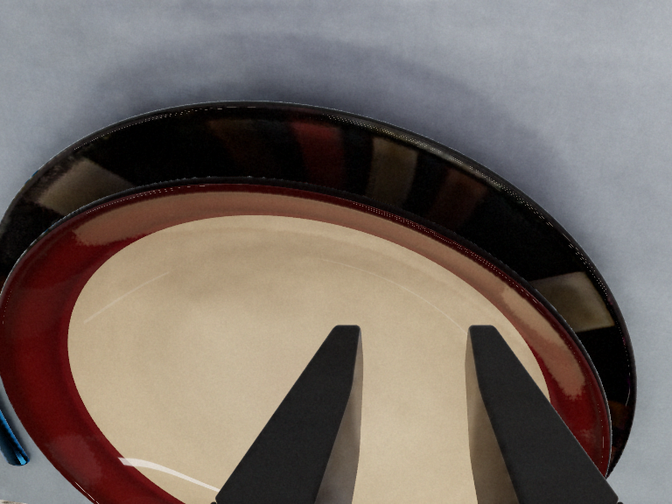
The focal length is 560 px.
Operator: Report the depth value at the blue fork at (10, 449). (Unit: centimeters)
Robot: 27.9 cm
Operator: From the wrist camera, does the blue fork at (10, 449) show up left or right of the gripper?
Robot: left
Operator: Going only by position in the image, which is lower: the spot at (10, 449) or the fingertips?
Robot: the spot at (10, 449)
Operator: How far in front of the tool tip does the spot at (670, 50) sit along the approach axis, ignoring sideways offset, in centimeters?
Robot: 8.5 cm
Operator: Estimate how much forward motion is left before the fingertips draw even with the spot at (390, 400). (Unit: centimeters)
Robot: 6.4 cm
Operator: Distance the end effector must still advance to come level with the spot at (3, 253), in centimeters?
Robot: 7.4 cm
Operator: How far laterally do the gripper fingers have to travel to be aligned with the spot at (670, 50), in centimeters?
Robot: right by 6.8 cm
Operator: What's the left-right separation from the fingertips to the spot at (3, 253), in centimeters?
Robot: left by 12.8 cm
